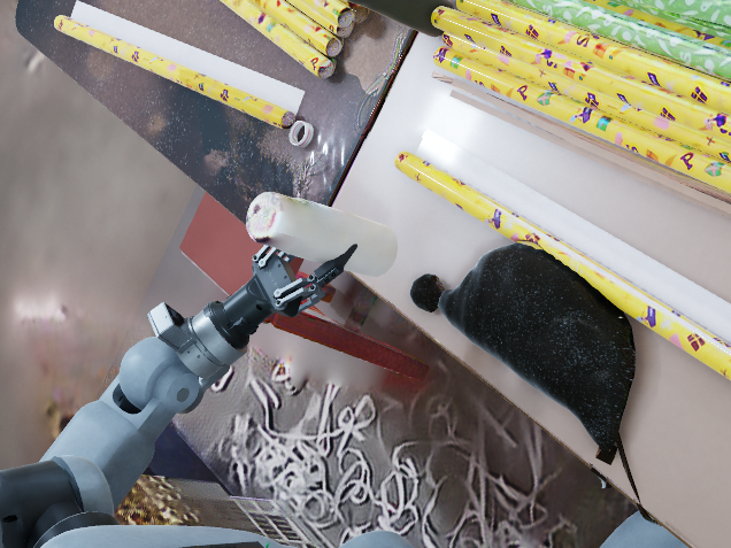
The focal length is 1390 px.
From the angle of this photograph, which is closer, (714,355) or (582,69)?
(714,355)

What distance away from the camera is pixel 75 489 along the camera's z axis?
1379 millimetres

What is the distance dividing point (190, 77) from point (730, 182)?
992 mm

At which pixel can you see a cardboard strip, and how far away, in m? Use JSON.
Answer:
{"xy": [547, 136], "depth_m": 1.691}

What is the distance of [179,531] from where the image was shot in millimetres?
1305

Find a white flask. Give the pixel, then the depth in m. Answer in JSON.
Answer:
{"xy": [308, 221], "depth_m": 1.601}

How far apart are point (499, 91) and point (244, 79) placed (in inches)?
21.11

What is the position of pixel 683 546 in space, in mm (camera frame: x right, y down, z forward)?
(461, 395, 2021)

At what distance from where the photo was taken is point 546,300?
1.584 m

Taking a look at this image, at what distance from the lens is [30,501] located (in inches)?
52.95

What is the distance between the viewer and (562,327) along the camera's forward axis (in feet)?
5.116

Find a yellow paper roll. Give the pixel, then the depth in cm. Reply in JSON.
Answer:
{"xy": [679, 325], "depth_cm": 148.5}

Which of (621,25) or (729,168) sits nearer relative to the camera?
(729,168)

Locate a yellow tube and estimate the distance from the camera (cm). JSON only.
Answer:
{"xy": [540, 59], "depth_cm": 165.6}

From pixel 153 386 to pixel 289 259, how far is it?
0.226 m

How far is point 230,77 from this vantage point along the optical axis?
215.4 centimetres

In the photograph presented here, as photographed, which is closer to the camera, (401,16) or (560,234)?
(560,234)

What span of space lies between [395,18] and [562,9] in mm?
246

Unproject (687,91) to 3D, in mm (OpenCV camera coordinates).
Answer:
(348, -197, 1506)

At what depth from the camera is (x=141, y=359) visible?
5.550 ft

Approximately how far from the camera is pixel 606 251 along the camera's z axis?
1600 mm
